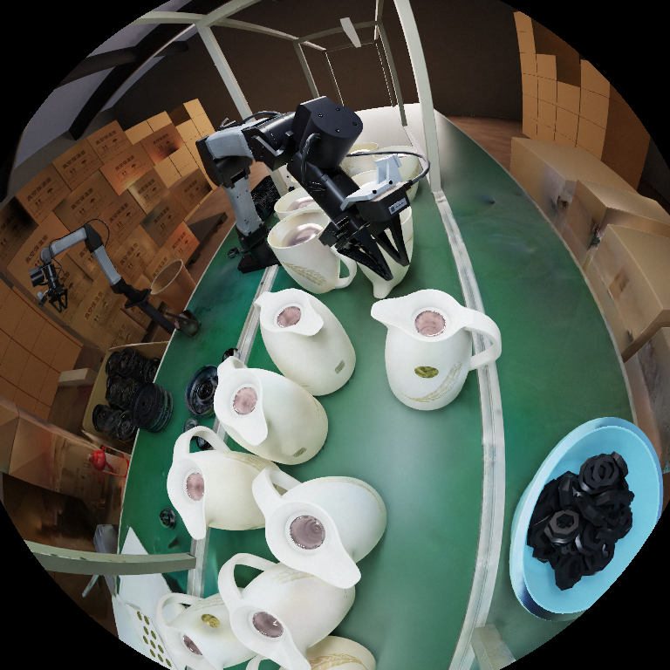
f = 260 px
> From this vantage point, how far off is the white kettle at x=438, y=319? A rough figure will do. Tell me briefly.
About 34 centimetres from the camera.
> Range to the spot at pixel x=406, y=535? A rough figure will do. Tell me briefly.
33 centimetres or so.
> Could you check which is nearer to the camera, the spot at pixel x=387, y=48 or the grey metal post at x=174, y=564? Tell me briefly.
The grey metal post at x=174, y=564, I think.
> please estimate depth for the spot at pixel x=523, y=373
A rough figure will do. Tell me briefly.
I'd say 41 centimetres.
> distance the spot at pixel x=523, y=373 and the white kettle at x=438, y=319
A rough figure will do. Tell me briefly.
Looks like 25 centimetres.
> distance camera the spot at pixel x=180, y=431
A rough figure will do. Tell me briefly.
It's 55 centimetres away.
> Guess how far the spot at pixel x=347, y=435 is from the lens. A rough figure will do. Tell me briefly.
Maybe 45 centimetres.
